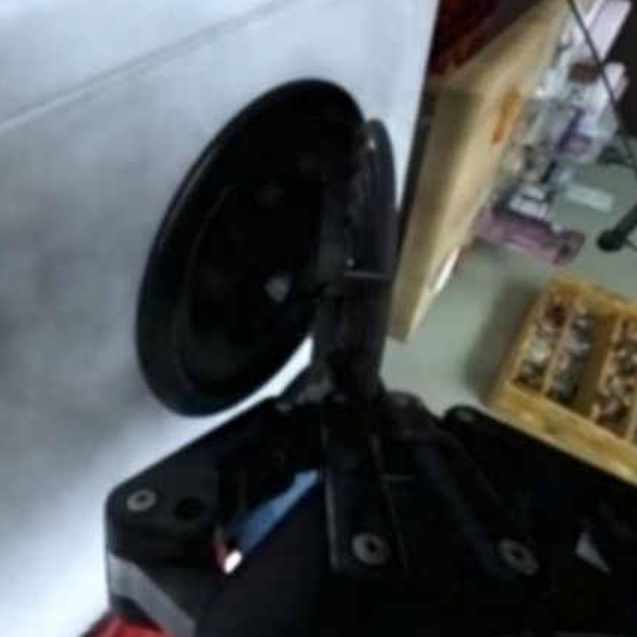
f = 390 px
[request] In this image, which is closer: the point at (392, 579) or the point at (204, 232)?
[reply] the point at (392, 579)
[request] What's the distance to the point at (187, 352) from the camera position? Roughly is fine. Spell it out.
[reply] twenty centimetres
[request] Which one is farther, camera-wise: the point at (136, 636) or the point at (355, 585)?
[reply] the point at (136, 636)
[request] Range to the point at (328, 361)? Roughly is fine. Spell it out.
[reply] sixteen centimetres
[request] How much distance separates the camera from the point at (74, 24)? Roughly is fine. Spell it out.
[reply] eight centimetres
